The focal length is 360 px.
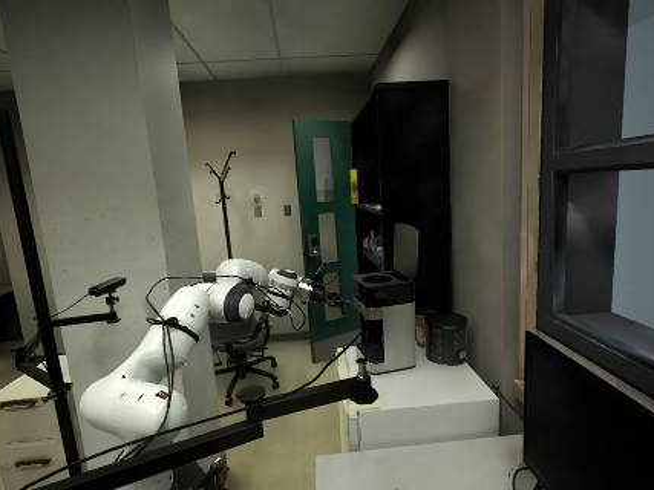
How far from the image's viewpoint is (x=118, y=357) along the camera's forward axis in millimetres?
1510

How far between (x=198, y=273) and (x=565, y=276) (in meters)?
1.576

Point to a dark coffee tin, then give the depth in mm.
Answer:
(437, 351), 1447 mm

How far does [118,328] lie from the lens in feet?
4.891

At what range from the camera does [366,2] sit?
6.950 ft

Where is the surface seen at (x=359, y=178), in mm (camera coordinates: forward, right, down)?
(2300, 205, -420)

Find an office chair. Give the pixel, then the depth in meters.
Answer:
[244, 340], 2.680 meters

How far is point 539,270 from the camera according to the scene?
118.7 centimetres

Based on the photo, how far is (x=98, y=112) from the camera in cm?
135.8

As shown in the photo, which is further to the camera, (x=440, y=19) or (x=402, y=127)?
(x=440, y=19)

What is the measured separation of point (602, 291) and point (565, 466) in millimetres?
661

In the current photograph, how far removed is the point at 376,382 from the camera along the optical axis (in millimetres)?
1359

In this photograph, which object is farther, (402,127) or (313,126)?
(313,126)

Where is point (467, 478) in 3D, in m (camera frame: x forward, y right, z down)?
(1.057, 0.410, 0.679)

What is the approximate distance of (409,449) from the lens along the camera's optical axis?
46.79 inches

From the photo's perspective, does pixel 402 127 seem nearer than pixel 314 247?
Yes

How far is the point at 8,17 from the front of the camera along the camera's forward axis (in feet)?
4.234

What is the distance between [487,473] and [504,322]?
47.4 cm

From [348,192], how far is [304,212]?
1.551 ft
